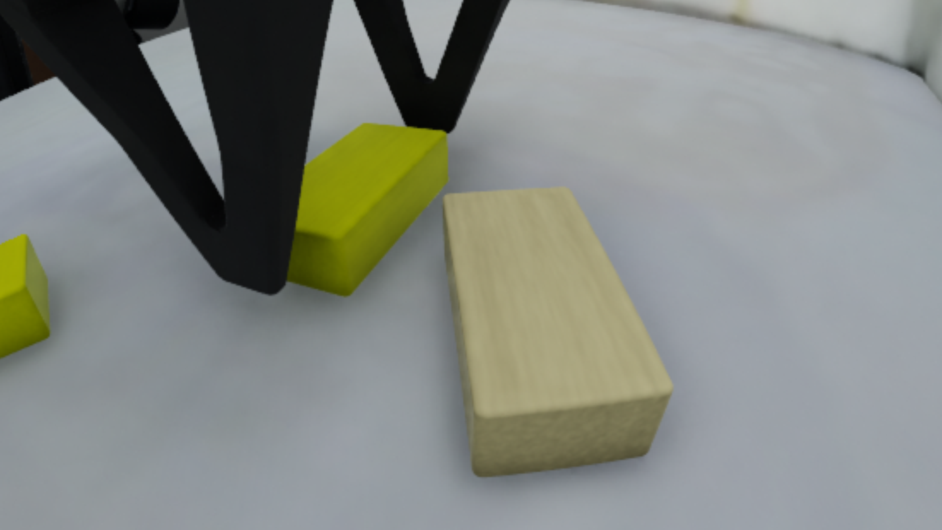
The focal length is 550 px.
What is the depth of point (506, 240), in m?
0.096
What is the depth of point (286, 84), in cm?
6.2
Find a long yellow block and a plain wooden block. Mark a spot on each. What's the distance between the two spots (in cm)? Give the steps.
Long yellow block: at (404, 170), depth ≈ 12.4 cm
Plain wooden block: at (575, 402), depth ≈ 6.5 cm
Gap in the image plane ≈ 4.2 cm
Depth gap = 12.4 - 6.5 = 5.9 cm
Total distance = √(gap in the image plane² + depth gap²) = √(4.2² + 5.9²) = 7.2 cm
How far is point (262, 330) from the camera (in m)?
0.104
